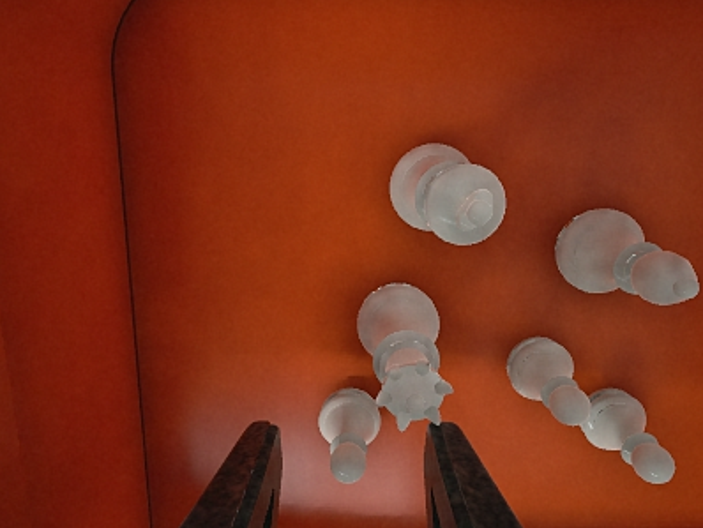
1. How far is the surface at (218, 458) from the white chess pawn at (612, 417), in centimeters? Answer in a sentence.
The distance separating the surface at (218, 458) and the white chess pawn at (612, 417) is roughly 10.4 cm.
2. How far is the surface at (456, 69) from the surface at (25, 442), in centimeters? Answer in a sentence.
The distance separating the surface at (456, 69) and the surface at (25, 442) is roughly 11.2 cm.
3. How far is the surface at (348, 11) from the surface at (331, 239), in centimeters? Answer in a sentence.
The distance separating the surface at (348, 11) and the surface at (331, 239) is roughly 5.1 cm.
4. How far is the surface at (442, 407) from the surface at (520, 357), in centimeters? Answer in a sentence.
The distance separating the surface at (442, 407) and the surface at (520, 357) is roughly 2.5 cm.
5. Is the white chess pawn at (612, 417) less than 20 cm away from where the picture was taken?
yes
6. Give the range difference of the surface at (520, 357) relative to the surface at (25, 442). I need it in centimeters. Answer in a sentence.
Along the optical axis, the surface at (520, 357) is offset behind the surface at (25, 442) by 3.4 cm.
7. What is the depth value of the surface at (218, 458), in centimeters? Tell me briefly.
The depth of the surface at (218, 458) is 13.2 cm.
